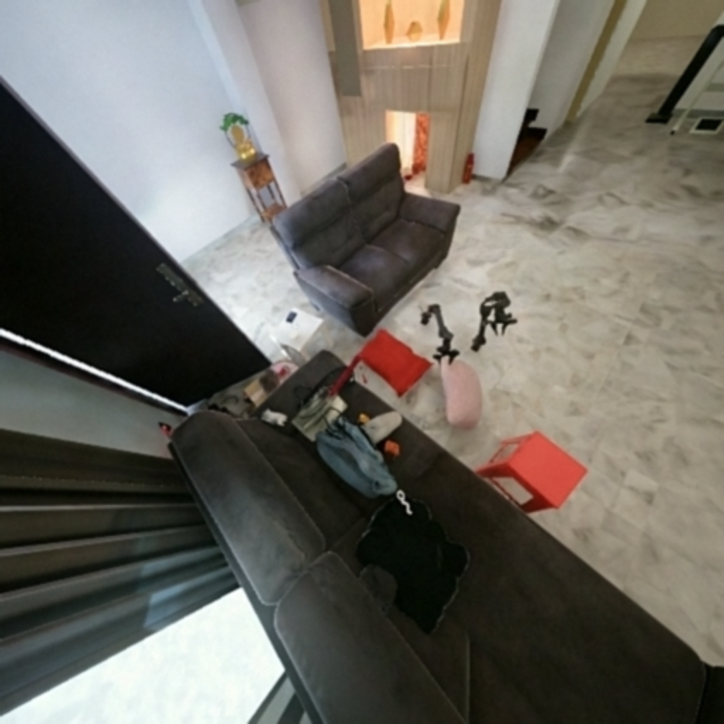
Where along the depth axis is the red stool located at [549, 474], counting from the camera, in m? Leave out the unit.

1.1

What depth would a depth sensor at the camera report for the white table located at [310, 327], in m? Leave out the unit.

1.9

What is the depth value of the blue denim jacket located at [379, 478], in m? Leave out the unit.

1.0

